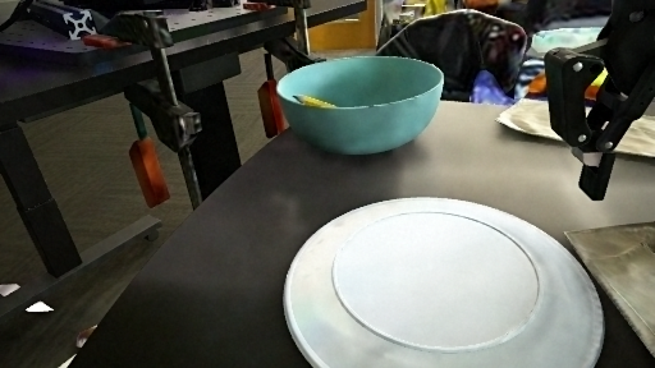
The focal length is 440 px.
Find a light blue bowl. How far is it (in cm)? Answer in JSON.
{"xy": [380, 113], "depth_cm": 37.8}
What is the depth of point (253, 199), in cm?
38.6
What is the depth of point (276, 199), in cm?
38.3
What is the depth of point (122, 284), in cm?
134.6
